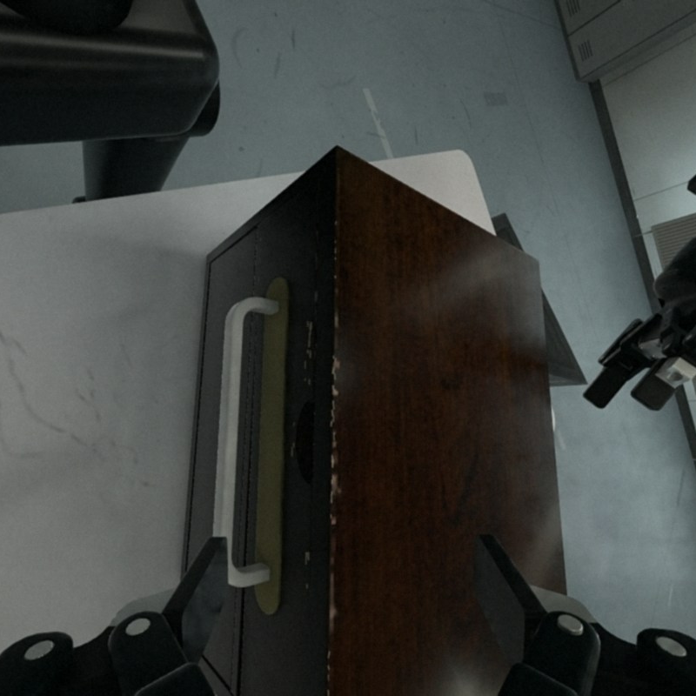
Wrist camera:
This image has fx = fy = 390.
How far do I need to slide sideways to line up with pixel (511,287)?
14.5 cm to the right.
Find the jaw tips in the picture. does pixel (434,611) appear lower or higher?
Lower.
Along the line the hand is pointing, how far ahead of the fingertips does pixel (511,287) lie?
20.6 cm.
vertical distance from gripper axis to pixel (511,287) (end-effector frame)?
11.0 cm up.
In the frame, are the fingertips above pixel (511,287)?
No.
